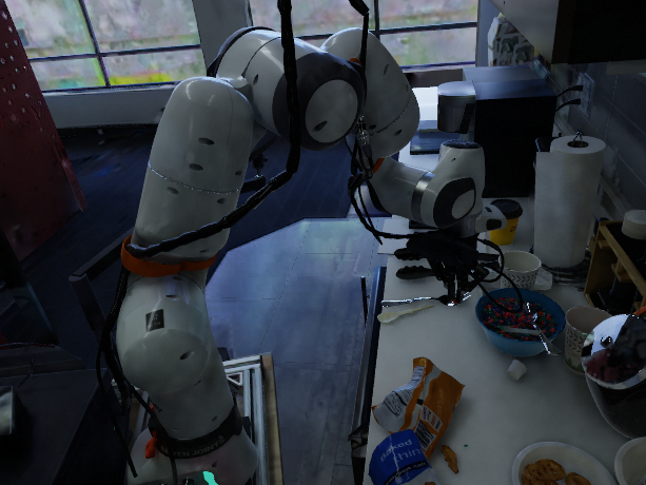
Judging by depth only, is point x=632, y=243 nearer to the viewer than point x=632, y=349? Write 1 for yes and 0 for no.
0
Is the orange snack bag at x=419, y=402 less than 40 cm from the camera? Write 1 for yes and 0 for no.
0
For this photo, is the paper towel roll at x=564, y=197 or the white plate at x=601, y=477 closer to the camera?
the white plate
